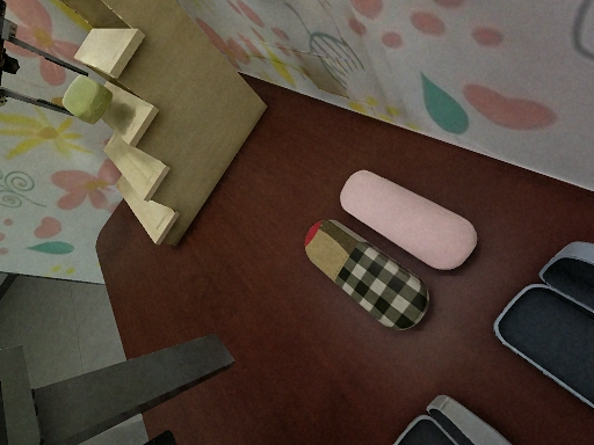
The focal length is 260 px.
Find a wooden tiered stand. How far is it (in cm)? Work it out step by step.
Pixel: (175, 137)
Opposite edges: (109, 125), (247, 82)
Size in pixels = √((247 - 109)² + (125 - 82)²) = 145 px
True size ≈ 24.7 cm
Depth = focal length · true size / size in pixels = 260 · 24.7 / 145 = 44.3 cm
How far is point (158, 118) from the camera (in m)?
0.406
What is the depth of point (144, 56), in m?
0.360
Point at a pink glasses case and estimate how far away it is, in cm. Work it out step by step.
Pixel: (405, 219)
Opposite edges: (342, 189), (470, 253)
Size in pixels = √((470 - 342)² + (253 - 189)²) = 143 px
True size ≈ 15.6 cm
Depth = focal length · true size / size in pixels = 260 · 15.6 / 143 = 28.4 cm
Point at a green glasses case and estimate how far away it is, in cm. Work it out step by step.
Pixel: (88, 99)
Opposite edges: (75, 116), (98, 82)
Size in pixels = √((98 - 75)² + (116 - 82)²) = 41 px
True size ≈ 5.8 cm
Depth = focal length · true size / size in pixels = 260 · 5.8 / 41 = 36.8 cm
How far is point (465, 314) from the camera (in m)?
0.255
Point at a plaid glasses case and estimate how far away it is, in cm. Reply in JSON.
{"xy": [400, 303], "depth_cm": 25.5}
